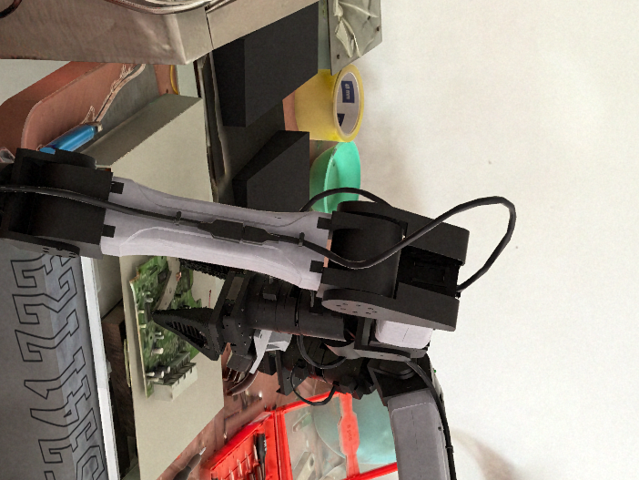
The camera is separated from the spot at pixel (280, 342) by 6.6 ft.
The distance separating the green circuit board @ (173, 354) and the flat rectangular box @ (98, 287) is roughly 0.4 ft.
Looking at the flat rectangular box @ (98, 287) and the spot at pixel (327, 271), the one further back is the flat rectangular box @ (98, 287).
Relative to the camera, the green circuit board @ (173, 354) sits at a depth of 6.7 ft.
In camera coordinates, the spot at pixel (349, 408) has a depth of 8.0 ft.
